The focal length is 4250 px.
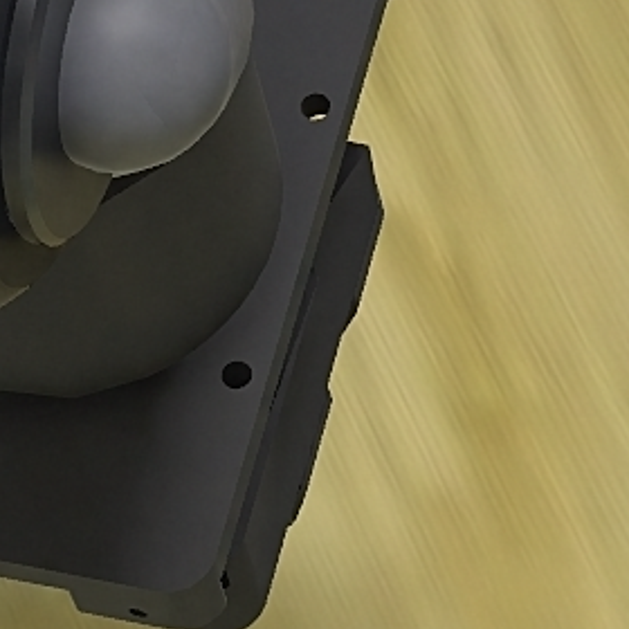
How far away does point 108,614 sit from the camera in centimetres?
54.4

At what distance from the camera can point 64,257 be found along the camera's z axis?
513mm

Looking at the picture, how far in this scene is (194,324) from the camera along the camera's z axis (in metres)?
0.54

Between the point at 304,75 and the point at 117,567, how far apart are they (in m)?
0.07

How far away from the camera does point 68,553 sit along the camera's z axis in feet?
1.76

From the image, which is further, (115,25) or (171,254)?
(171,254)

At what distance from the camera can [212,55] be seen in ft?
1.47

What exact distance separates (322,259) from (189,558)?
2.19 inches

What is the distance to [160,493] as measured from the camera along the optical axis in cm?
53.8

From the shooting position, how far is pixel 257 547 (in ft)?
1.80

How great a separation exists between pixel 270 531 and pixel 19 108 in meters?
0.14

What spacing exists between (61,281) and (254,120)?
0.03 meters

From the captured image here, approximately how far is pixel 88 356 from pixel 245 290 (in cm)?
2.4

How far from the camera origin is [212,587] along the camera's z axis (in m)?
0.54

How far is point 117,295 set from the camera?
1.722ft

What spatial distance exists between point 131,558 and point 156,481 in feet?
0.04

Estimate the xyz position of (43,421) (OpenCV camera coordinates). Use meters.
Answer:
(-0.035, 0.014, 0.545)

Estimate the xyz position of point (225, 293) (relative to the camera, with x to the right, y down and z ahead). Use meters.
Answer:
(-0.011, -0.003, 0.543)

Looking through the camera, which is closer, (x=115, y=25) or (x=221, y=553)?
(x=115, y=25)

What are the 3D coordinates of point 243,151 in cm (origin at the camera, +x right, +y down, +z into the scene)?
(-0.9, -2.0, 52.8)
